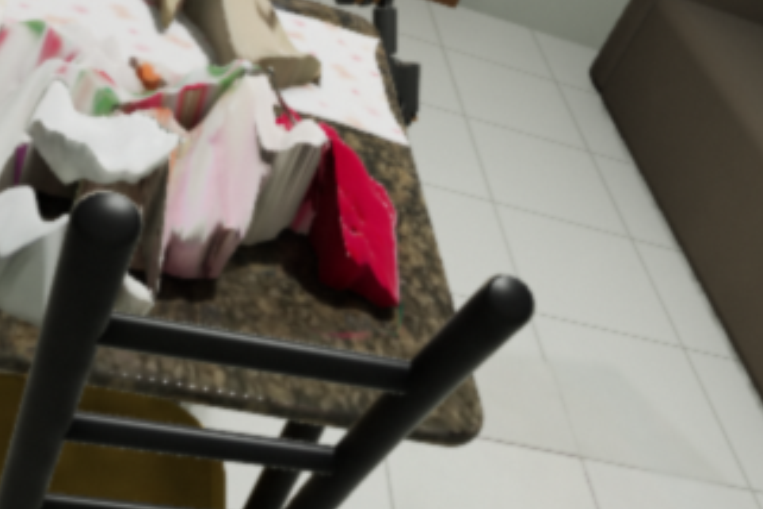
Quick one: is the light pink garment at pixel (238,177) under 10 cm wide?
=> Yes
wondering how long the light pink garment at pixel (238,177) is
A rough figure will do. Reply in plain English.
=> The actual length of the light pink garment at pixel (238,177) is close to 17 cm.
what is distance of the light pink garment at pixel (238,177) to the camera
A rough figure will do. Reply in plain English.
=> The camera is separated from the light pink garment at pixel (238,177) by 83 cm.
